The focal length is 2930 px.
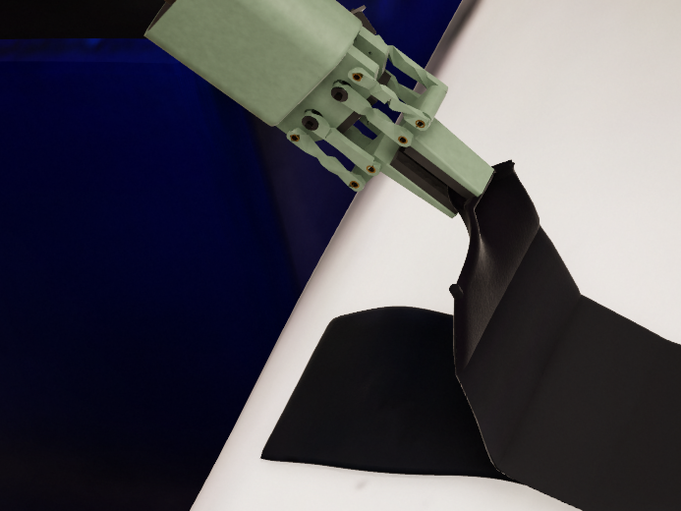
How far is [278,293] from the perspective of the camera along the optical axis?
2272 millimetres

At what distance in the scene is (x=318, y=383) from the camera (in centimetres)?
183.6

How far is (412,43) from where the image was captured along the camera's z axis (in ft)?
8.113

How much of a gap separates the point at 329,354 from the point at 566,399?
0.601 feet

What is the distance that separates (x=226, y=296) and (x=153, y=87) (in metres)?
0.203

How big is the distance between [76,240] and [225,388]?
17.7 centimetres

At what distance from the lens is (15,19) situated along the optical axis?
2.456 meters

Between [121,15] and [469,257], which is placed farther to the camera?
[121,15]

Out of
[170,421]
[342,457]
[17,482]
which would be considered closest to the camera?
[342,457]

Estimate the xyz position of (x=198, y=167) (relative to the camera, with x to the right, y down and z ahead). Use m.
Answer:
(-0.106, -0.066, 2.190)

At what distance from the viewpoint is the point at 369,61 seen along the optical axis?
1663 mm

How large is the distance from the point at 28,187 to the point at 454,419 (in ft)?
1.954

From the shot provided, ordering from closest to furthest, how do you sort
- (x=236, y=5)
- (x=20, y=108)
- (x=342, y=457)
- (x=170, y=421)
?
(x=236, y=5), (x=342, y=457), (x=20, y=108), (x=170, y=421)

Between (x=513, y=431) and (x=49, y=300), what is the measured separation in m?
0.725

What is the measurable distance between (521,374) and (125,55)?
1.802ft

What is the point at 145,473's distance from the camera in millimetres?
2493

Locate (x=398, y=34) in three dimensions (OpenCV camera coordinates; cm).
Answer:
(4.9, -18.5, 245.6)

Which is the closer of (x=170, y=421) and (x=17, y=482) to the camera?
(x=170, y=421)

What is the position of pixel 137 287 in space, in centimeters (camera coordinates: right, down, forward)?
(-16.0, 2.5, 230.3)

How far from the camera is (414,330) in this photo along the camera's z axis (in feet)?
6.053

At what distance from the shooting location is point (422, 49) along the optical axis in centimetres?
248.5

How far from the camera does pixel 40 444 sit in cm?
251.7

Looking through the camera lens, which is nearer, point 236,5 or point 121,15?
point 236,5
